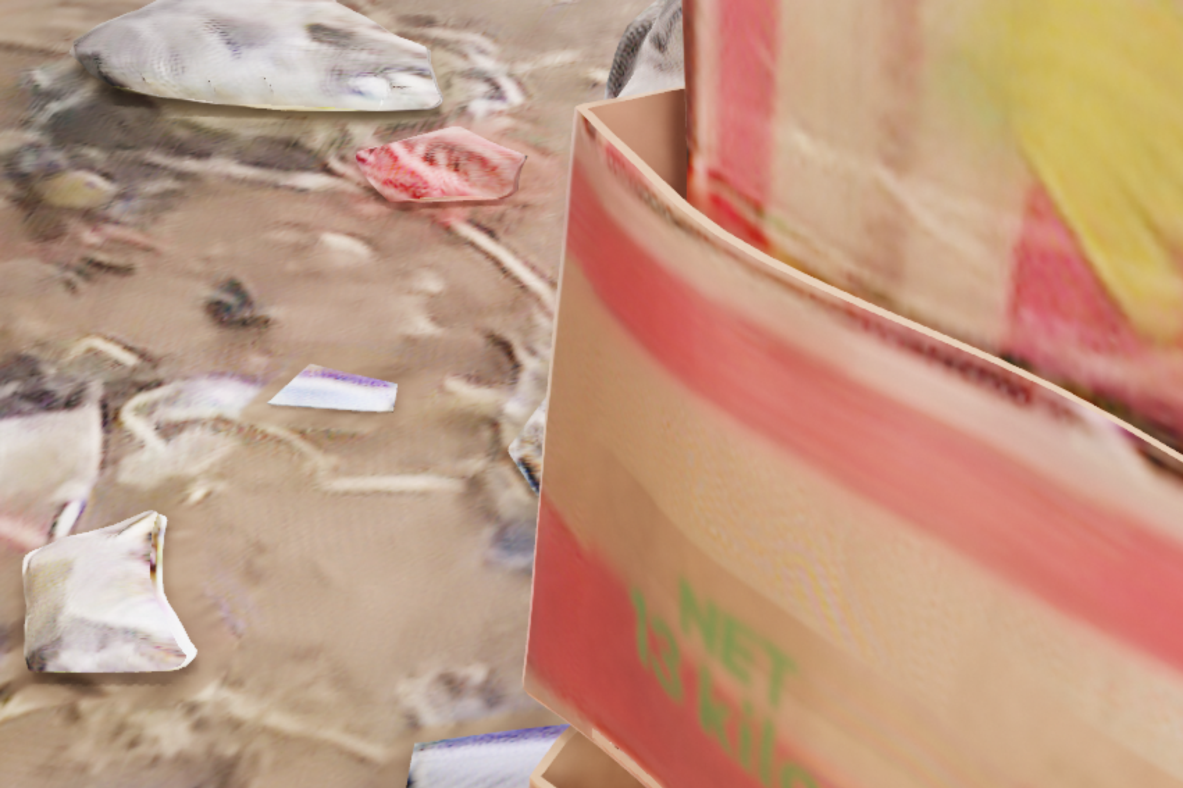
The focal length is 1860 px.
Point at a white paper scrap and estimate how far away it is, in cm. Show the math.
Position in the image: (324, 382)
Opposite edges: (287, 384), (395, 392)
Span in the image = √((395 - 287)² + (392 - 384)²) = 108 px
Physical span ≈ 9.0 cm
Distance from the camera = focal length × physical span / span in the image = 1860 × 9.0 / 108 = 155.0 cm
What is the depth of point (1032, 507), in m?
0.523
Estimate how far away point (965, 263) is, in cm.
58.4
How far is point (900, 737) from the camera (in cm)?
59.7
